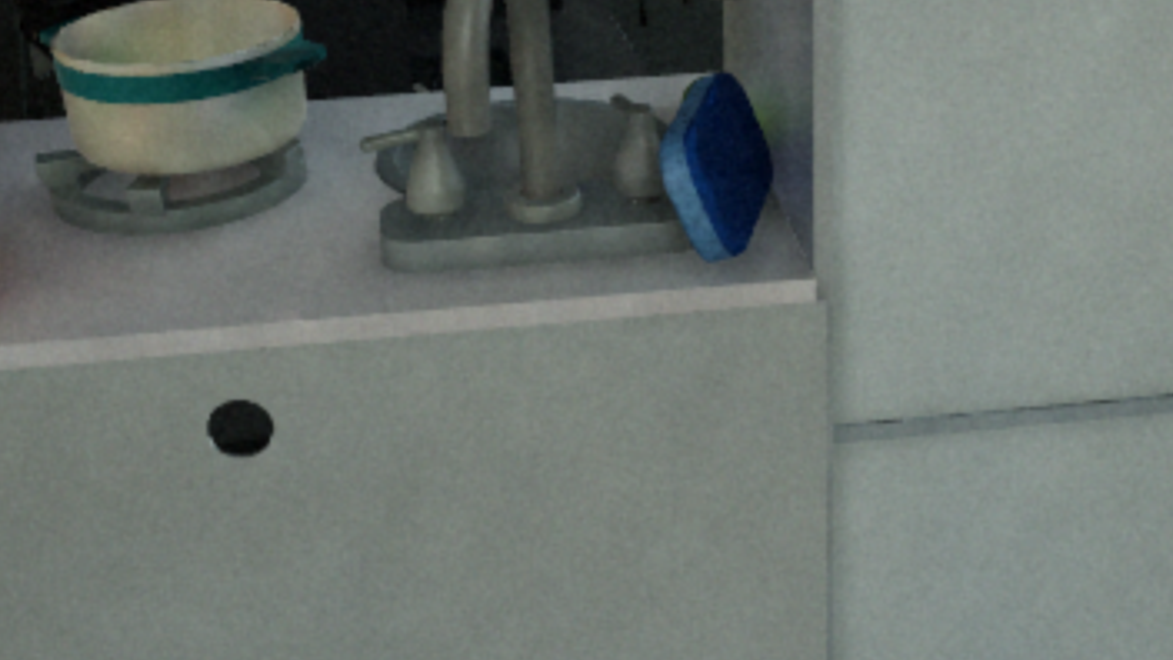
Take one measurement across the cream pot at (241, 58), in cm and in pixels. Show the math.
True size ~ 13.0 cm
Edge pixels: (63, 104), (319, 61)
Size in pixels = sqrt((319 - 63)**2 + (104 - 61)**2) = 260 px
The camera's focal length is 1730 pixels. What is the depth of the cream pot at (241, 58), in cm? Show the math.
Depth = focal length * true size / size in pixels = 1730 * 13.0 / 260 = 86.5 cm
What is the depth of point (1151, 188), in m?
0.808
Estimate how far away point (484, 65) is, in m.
0.718
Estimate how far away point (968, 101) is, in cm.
78.1
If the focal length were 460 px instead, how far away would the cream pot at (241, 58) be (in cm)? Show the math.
Depth = focal length * true size / size in pixels = 460 * 13.0 / 260 = 23.0 cm
